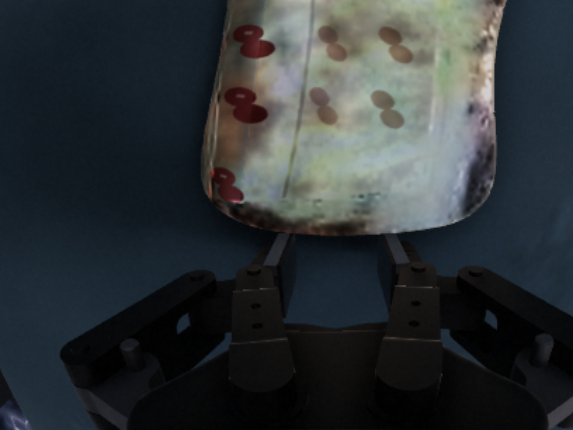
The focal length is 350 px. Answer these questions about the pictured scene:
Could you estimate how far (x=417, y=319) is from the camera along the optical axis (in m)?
0.075

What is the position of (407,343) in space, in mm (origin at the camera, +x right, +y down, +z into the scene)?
(23, 26, 64)

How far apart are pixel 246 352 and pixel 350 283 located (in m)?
0.120

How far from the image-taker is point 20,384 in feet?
0.877

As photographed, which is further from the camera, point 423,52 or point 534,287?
point 534,287

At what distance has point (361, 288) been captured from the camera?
0.179 m

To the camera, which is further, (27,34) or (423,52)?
(27,34)

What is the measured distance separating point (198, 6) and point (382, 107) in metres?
0.103

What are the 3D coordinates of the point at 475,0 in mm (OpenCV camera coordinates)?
(77, -88, 112)

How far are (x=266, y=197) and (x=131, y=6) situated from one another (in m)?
0.125

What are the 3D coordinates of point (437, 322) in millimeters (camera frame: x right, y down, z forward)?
(33, 25, 73)

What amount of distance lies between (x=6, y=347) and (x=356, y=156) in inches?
13.97

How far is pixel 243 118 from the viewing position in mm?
147

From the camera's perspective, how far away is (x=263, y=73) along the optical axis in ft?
0.458

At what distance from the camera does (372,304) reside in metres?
0.181

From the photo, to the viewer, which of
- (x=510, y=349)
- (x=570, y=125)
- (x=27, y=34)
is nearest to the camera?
(x=510, y=349)

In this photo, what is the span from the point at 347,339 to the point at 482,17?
0.439ft

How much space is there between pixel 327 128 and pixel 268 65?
0.037m

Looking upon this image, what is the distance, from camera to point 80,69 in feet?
0.546

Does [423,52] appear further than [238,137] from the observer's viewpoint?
No

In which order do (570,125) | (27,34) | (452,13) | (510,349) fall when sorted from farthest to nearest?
(27,34), (570,125), (452,13), (510,349)

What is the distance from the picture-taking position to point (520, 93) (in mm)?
139

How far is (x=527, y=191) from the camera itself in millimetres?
153
